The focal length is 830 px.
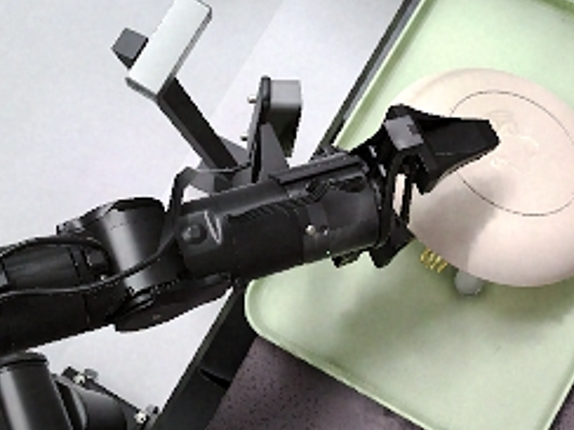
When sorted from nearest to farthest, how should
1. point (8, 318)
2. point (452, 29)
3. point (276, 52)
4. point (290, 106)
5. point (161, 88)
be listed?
point (8, 318), point (290, 106), point (161, 88), point (452, 29), point (276, 52)

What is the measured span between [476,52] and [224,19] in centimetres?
30.5

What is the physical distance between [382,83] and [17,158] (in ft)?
1.335

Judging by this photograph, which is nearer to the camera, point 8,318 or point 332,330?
point 8,318

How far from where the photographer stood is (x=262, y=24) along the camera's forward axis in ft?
2.936

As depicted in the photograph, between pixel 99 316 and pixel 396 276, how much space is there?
282 mm

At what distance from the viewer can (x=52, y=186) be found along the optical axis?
0.883 m

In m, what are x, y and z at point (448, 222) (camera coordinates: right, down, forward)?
(0.111, 0.005, 0.564)

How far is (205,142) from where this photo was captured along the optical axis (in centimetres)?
75.3

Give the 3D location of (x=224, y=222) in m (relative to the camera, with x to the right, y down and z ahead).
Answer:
(-0.035, 0.004, 0.481)

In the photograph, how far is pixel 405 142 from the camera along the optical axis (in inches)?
18.33

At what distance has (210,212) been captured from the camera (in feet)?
1.587

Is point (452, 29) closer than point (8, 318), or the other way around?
point (8, 318)

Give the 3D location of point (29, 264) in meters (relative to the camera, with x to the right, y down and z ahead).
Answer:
(-0.131, 0.026, 0.443)

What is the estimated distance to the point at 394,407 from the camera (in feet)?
2.040

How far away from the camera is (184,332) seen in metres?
0.800

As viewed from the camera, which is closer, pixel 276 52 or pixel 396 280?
pixel 396 280

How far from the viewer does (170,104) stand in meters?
0.677

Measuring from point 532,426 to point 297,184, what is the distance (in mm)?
272

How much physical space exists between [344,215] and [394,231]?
0.086m

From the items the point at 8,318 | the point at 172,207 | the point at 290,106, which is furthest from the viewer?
the point at 290,106

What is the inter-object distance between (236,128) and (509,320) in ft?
1.181

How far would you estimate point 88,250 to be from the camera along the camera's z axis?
0.450 metres
